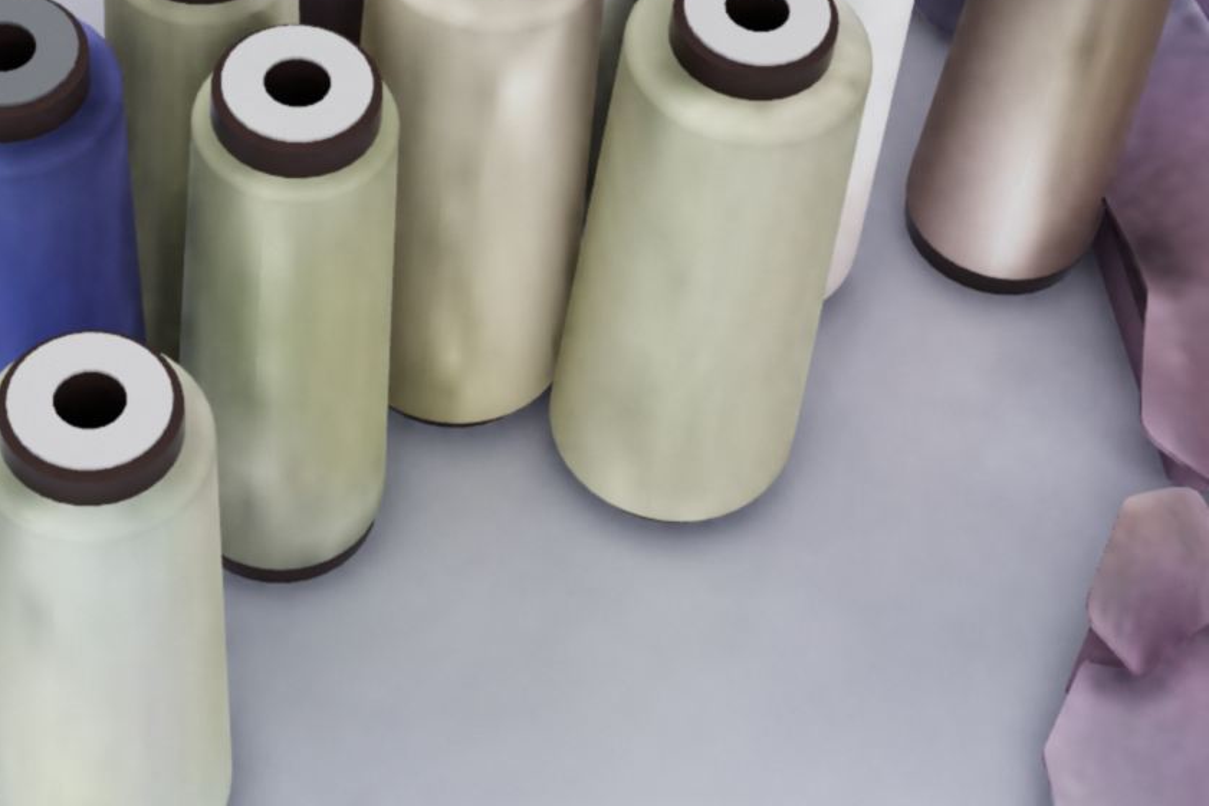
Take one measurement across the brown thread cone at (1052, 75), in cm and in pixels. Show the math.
Physical size ≈ 3.7 cm
Edge pixels: (951, 42), (1139, 104)
Size in pixels = √((1139 - 951)² + (104 - 42)²) = 198 px
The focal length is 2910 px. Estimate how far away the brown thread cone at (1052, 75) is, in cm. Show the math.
Distance = focal length × physical size / size in pixels = 2910 × 3.7 / 198 = 54.4 cm
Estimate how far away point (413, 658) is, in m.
0.532
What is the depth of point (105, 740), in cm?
45.5
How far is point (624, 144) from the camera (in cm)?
48.0
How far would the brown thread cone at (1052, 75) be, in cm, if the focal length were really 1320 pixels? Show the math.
Distance = focal length × physical size / size in pixels = 1320 × 3.7 / 198 = 24.7 cm
